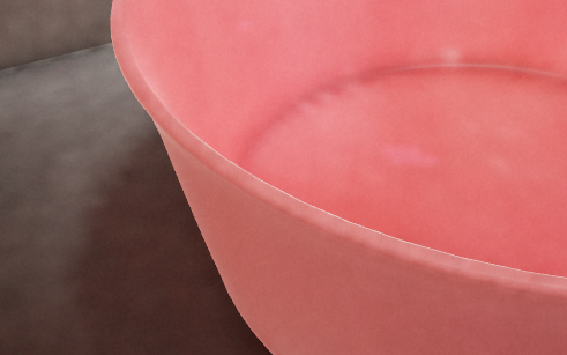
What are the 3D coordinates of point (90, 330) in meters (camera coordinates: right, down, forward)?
(-0.035, 0.027, 0.134)

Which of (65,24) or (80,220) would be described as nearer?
(80,220)

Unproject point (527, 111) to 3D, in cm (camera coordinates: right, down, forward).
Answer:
(5.0, -1.4, 15.2)

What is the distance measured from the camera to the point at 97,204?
158 mm

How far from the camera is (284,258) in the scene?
77mm

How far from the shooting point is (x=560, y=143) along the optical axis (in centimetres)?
14.3

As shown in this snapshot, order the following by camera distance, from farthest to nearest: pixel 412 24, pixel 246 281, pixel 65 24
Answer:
pixel 65 24
pixel 412 24
pixel 246 281

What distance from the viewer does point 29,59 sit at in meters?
0.198

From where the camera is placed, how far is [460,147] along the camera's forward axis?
0.143m

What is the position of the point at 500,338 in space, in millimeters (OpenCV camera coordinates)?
(20, 15, 68)

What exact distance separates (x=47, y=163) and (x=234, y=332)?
65mm

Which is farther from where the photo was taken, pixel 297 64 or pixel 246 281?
pixel 297 64

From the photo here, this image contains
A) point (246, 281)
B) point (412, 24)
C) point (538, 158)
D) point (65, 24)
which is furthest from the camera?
point (65, 24)

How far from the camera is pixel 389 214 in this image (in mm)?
130

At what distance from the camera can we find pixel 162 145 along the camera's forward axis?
17.3cm

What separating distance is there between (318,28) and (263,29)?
1.5 centimetres

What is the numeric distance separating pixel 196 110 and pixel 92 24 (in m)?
0.092

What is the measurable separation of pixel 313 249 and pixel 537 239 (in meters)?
0.067

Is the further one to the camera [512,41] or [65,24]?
[65,24]

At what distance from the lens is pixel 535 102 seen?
0.154 m

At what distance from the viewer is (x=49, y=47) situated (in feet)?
0.652

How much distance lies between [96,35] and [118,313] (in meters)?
0.095
